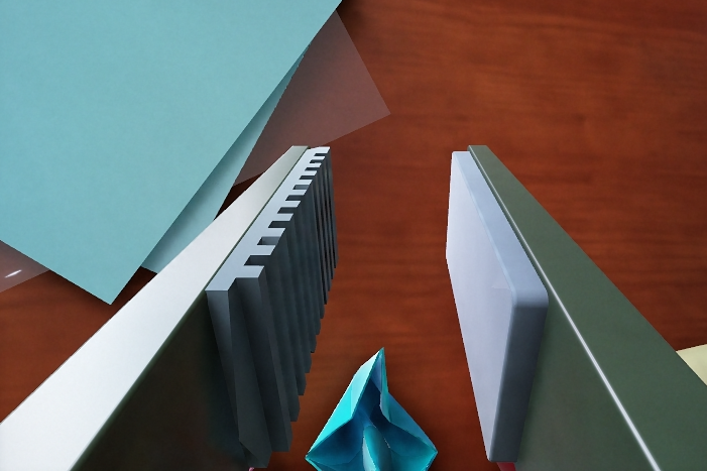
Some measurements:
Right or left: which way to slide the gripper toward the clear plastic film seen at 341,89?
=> left
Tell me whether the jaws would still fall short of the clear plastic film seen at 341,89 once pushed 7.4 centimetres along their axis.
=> yes
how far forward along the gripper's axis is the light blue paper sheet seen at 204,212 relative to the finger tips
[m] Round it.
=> 0.06 metres
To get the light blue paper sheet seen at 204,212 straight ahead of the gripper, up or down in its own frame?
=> down
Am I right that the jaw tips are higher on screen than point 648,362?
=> yes
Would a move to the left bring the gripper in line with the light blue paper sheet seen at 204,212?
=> yes
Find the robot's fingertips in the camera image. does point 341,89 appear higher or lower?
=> higher
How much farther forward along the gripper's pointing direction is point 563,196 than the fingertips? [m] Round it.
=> 0.10 metres
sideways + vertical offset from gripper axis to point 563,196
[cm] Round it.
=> 7 centimetres to the right, 4 centimetres down
